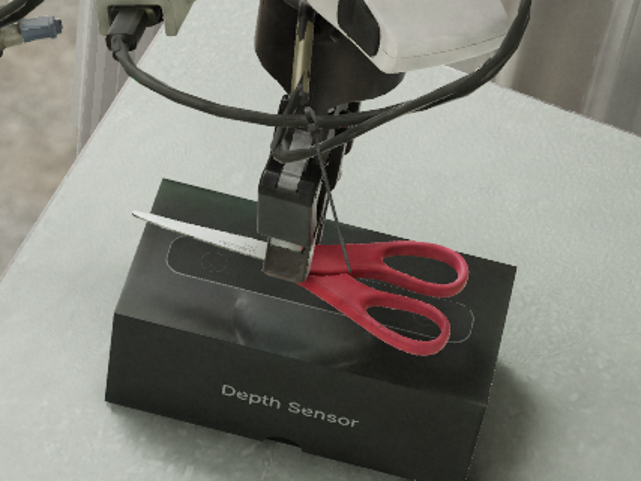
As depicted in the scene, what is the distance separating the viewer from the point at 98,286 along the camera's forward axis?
4.671ft

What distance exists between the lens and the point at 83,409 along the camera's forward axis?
1365 mm

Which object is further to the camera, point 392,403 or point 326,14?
point 392,403

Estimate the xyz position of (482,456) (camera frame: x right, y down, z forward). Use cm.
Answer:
(8.8, 11.7, 137.9)

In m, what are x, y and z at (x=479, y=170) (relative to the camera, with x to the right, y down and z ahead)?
(0.095, -0.042, 1.521)

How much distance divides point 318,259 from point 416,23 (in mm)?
216

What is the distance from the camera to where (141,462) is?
1.347m

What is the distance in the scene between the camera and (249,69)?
155.3cm

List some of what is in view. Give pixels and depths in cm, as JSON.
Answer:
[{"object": "red scissors", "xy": [323, 268], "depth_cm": 128.9}]

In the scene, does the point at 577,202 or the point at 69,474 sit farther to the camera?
the point at 577,202

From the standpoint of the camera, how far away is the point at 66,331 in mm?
1399

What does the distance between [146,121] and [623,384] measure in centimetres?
32.5

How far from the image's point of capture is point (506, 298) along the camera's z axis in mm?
1355

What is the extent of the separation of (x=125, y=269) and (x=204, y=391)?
12.0 centimetres

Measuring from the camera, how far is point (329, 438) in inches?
53.19

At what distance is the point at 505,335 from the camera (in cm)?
143.8

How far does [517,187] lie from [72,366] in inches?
11.89

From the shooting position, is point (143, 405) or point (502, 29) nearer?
point (502, 29)
